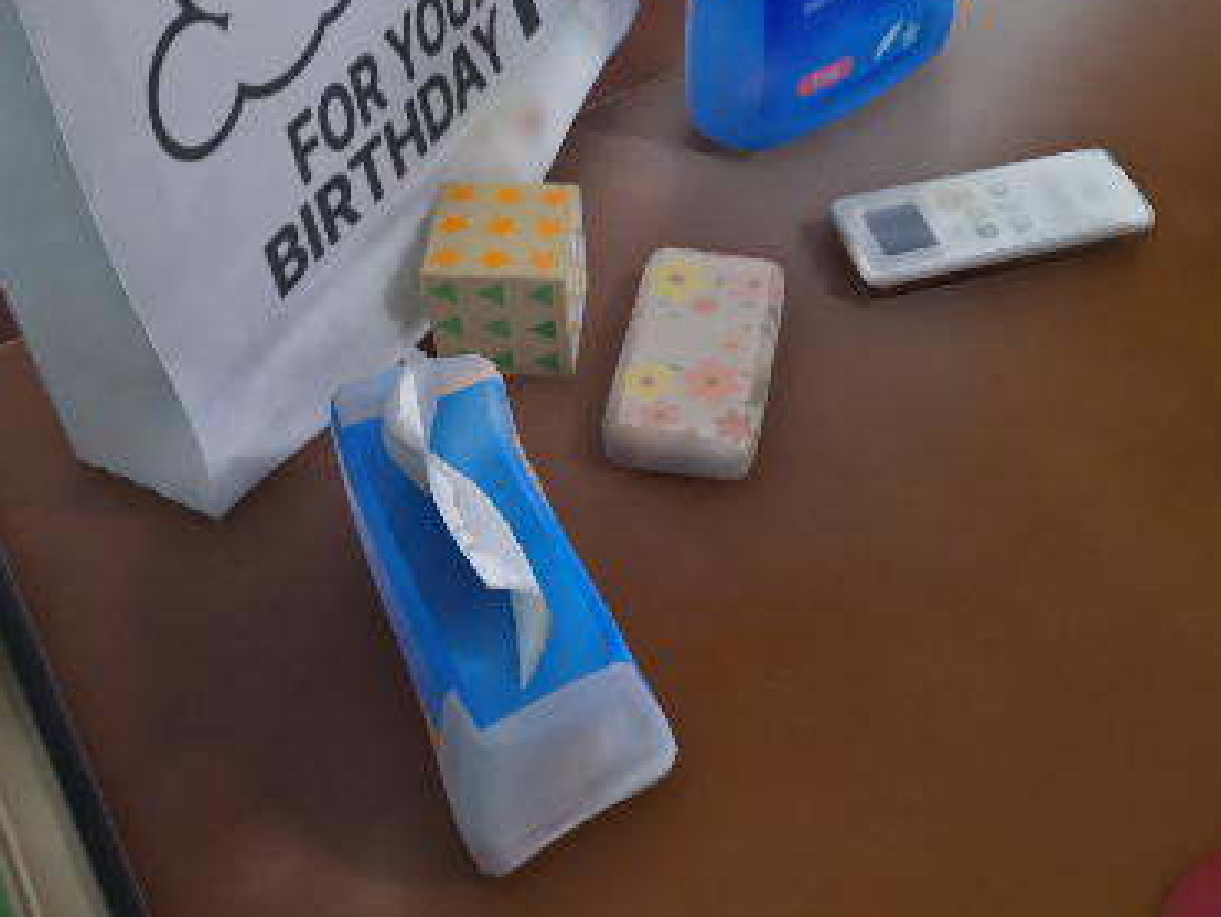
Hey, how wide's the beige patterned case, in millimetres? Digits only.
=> 58
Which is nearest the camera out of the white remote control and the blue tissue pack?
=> blue tissue pack
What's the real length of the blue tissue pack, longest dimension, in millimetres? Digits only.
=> 155
